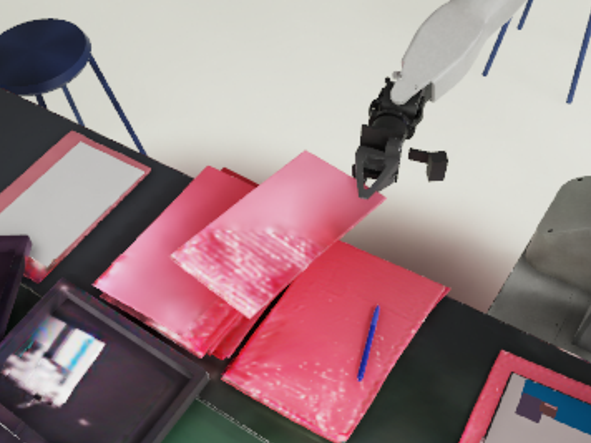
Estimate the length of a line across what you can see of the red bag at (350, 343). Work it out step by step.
Physical size ~ 19.4 cm
Endpoints: (280, 299), (391, 369)
Apparent size = sqrt((391 - 280)**2 + (369 - 299)**2) = 131 px
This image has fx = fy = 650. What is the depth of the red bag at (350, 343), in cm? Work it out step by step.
Depth = focal length * physical size / apparent size = 650 * 19.4 / 131 = 96.3 cm
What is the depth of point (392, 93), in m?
1.028
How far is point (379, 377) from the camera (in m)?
0.886
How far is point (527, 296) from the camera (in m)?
1.520
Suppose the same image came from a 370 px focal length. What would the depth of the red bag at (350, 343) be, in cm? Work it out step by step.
Depth = focal length * physical size / apparent size = 370 * 19.4 / 131 = 54.8 cm
